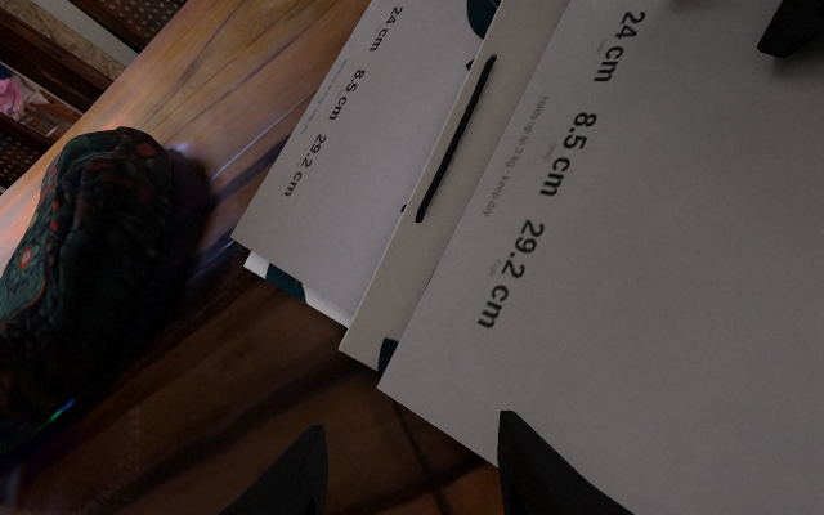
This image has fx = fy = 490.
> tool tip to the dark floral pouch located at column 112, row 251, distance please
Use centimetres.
33.7 centimetres
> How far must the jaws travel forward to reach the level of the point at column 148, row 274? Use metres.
0.265 metres
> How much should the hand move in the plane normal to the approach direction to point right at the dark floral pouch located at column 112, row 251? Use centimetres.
left: 22.1 centimetres, down: 5.9 centimetres
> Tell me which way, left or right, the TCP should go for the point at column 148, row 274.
left
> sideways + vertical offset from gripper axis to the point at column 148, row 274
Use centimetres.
left: 20.9 centimetres, down: 8.6 centimetres
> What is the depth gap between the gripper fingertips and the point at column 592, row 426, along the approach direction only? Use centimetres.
3.7 centimetres
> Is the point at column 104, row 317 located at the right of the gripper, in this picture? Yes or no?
no
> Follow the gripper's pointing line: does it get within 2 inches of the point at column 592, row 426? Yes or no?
no
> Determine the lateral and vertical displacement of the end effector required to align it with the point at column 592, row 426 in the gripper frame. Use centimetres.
right: 5.8 centimetres, down: 3.1 centimetres
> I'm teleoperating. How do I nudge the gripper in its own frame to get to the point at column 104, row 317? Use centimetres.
left: 22.2 centimetres, down: 9.9 centimetres, forward: 22.2 centimetres
